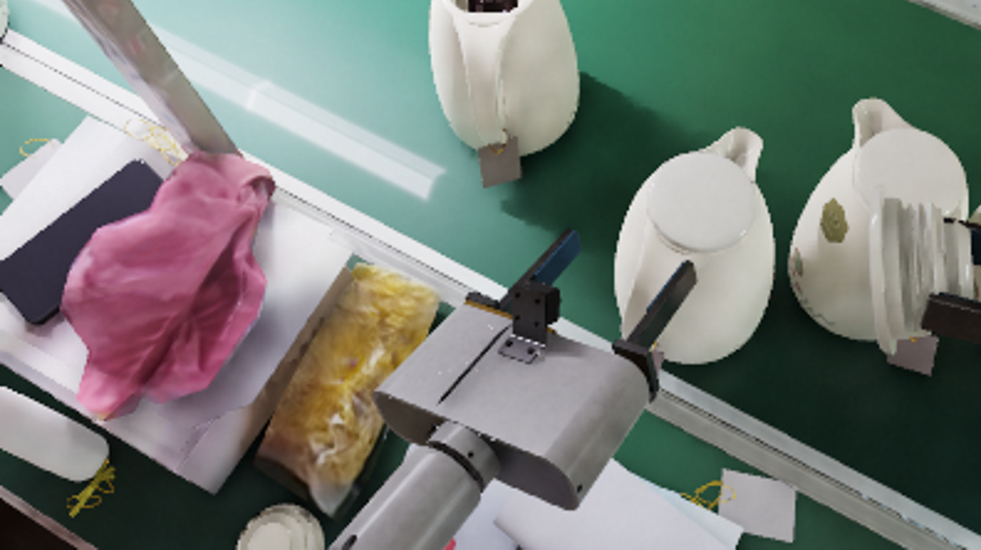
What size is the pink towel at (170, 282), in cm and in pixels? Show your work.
Actual size ≈ 23.9 cm
Edges: (83, 405), (256, 163)
Size in the image = √((256 - 83)² + (405 - 163)²) = 297 px
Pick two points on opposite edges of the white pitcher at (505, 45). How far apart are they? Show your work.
Actual size ≈ 13.3 cm
Edges: (433, 68), (569, 27)
Size in the image = √((569 - 433)² + (68 - 27)²) = 142 px
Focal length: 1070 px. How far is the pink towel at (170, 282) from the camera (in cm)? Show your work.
Distance from the camera = focal length · actual size / size in the image = 1070 · 23.9 / 297 = 86.1 cm
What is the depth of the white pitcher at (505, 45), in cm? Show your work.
Distance from the camera = focal length · actual size / size in the image = 1070 · 13.3 / 142 = 100.2 cm
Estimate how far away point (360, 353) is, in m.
0.937
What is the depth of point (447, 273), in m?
1.024
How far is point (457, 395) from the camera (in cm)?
67.0
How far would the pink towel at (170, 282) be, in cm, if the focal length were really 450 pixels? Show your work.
Distance from the camera = focal length · actual size / size in the image = 450 · 23.9 / 297 = 36.2 cm
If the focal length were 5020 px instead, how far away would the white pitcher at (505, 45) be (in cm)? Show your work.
Distance from the camera = focal length · actual size / size in the image = 5020 · 13.3 / 142 = 470.2 cm
